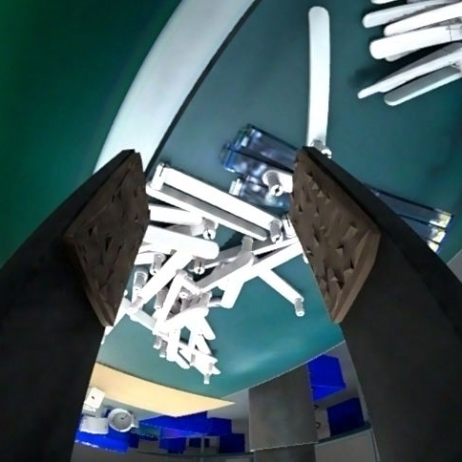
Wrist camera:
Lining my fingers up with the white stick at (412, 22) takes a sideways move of 13 centimeters to the right.
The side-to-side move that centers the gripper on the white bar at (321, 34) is 7 centimeters to the right.
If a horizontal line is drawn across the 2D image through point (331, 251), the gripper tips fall above it.
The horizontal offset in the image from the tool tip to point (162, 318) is 5 centimeters to the left.
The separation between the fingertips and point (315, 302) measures 25 centimeters.
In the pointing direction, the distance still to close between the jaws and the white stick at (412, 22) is 8 centimeters.
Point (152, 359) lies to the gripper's left.
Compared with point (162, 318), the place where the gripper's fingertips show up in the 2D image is higher.
